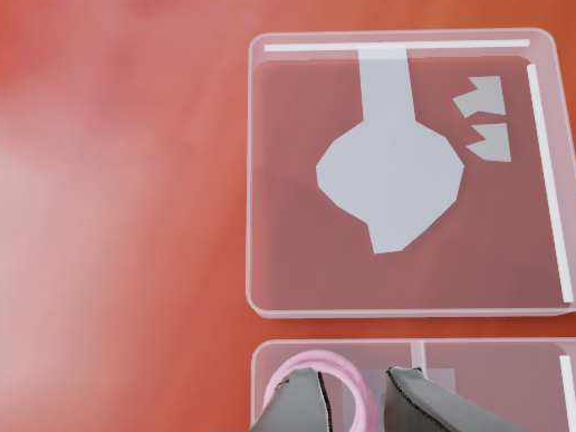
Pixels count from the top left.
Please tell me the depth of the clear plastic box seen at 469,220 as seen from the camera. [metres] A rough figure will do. 0.12 metres
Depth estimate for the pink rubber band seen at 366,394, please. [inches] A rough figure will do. 4 inches
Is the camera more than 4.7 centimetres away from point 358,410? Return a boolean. True
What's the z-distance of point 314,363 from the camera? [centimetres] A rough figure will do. 11 centimetres
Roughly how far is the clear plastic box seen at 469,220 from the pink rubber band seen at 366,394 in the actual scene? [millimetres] 45 millimetres
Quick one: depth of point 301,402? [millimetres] 61 millimetres
